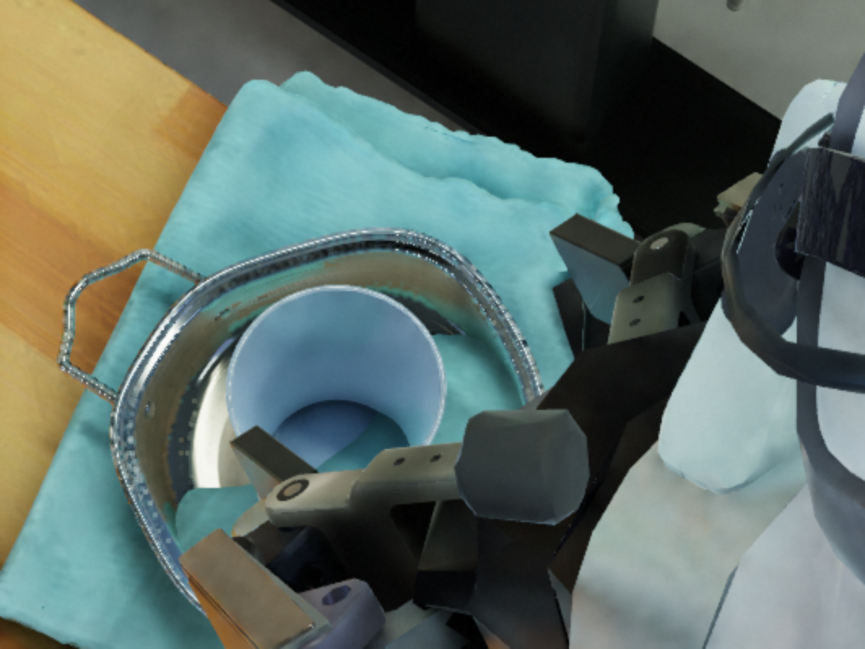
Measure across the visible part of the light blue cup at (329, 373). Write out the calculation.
True size ≈ 4.8 cm
Edge pixels: (226, 395), (438, 352)
Size in the image = √((438 − 226)² + (395 − 352)²) = 216 px
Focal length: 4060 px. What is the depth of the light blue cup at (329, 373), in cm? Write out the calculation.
Distance = focal length × true size ÷ size in the image = 4060 × 4.8 ÷ 216 = 90.2 cm
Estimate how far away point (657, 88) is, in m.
1.590
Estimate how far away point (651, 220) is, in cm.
156.9
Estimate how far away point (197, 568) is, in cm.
74.3
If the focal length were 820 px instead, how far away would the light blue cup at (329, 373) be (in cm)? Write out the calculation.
Distance = focal length × true size ÷ size in the image = 820 × 4.8 ÷ 216 = 18.2 cm
